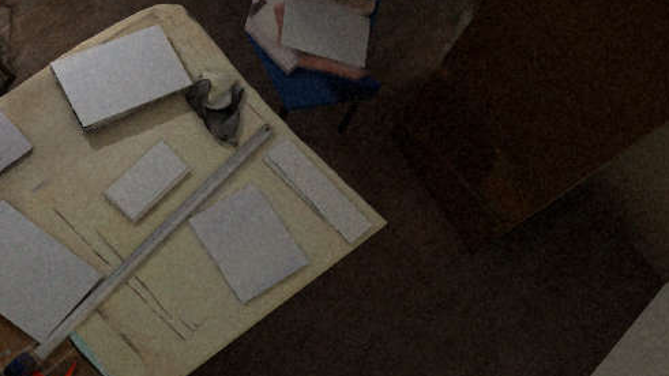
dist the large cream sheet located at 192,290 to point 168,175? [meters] 0.30 m
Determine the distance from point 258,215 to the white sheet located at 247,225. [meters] 0.04 m
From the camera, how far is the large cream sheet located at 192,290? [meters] 1.93 m
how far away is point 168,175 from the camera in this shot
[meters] 2.01 m
